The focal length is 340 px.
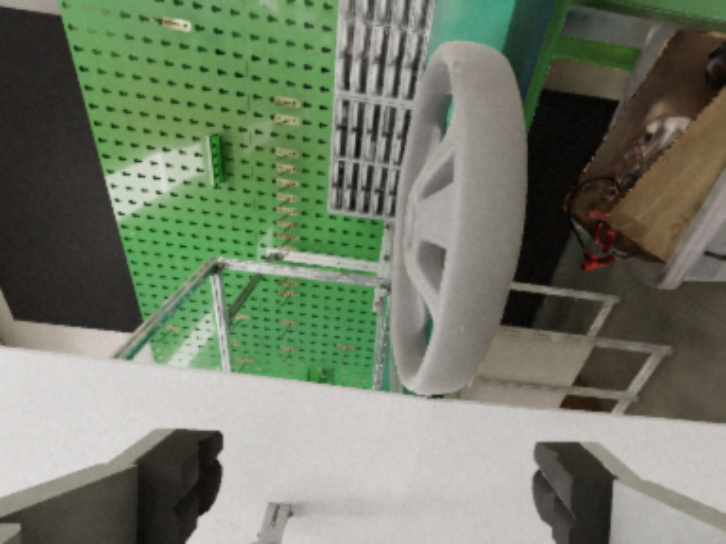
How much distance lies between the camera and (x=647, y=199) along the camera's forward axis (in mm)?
580

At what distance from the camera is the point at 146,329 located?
0.597 m

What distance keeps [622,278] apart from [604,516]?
1.428 meters

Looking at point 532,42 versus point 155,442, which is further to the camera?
point 532,42

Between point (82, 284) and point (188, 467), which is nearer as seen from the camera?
point (188, 467)

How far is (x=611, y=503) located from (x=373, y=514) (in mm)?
616

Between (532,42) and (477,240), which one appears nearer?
(477,240)

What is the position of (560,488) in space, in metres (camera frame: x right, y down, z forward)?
(0.043, 0.046, 0.069)

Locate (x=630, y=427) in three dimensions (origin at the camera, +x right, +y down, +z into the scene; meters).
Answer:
(0.359, 0.207, 0.423)

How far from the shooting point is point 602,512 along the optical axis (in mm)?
65

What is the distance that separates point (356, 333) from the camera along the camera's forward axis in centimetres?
149.0

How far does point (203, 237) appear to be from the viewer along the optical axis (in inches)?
52.19

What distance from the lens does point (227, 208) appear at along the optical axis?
4.131ft

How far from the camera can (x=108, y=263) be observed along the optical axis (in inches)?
59.86

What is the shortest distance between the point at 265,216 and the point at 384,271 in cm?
47.2

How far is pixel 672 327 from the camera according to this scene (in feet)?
3.087

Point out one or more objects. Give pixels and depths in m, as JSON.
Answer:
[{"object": "gray wheel", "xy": [477, 161], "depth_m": 0.171}]

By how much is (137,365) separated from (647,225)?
85.0cm
